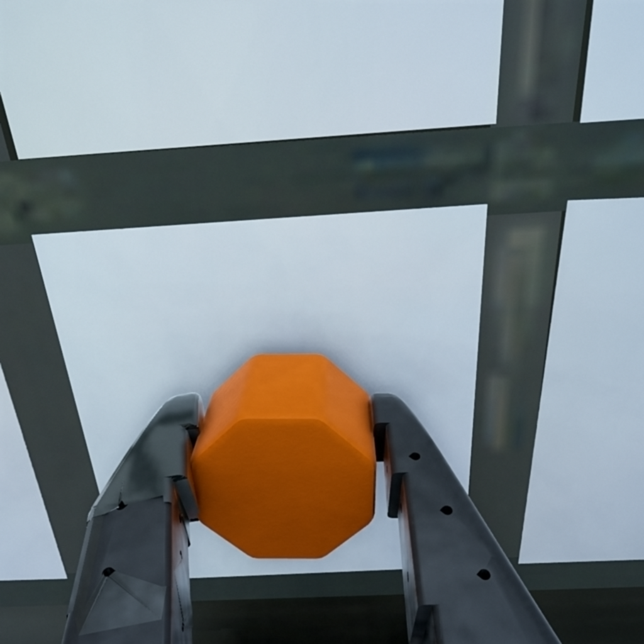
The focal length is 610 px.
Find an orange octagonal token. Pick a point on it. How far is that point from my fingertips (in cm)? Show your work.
Where the fingertips would meet: at (294, 402), depth ~ 11.0 cm
Orange octagonal token: at (253, 460), depth ~ 9.5 cm
Ahead = object depth - fingertip depth = 9.5 - 11.0 = -1.5 cm
Right of the fingertips ~ -0.6 cm
Down from the fingertips ~ 0.7 cm
Straight-line distance = sqrt(ahead**2 + right**2 + down**2) = sqrt((-1.5)**2 + (-0.6)**2 + 0.7**2) = 1.8 cm
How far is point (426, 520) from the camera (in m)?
0.086
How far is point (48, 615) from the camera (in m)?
0.163
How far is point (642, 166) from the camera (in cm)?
11.1
